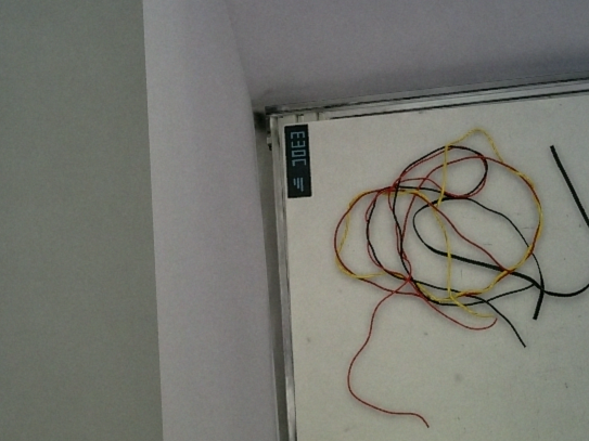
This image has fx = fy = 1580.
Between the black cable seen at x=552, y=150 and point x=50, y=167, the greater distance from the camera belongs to point x=50, y=167.
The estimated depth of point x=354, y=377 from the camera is 2.12 meters.
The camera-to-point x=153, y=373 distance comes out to 2.97 meters.
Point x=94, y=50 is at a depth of 3.20 meters.
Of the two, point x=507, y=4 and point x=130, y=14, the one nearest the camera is point x=507, y=4.
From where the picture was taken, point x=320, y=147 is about 2.24 meters away.
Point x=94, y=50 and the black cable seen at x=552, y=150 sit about 1.29 meters from each other.
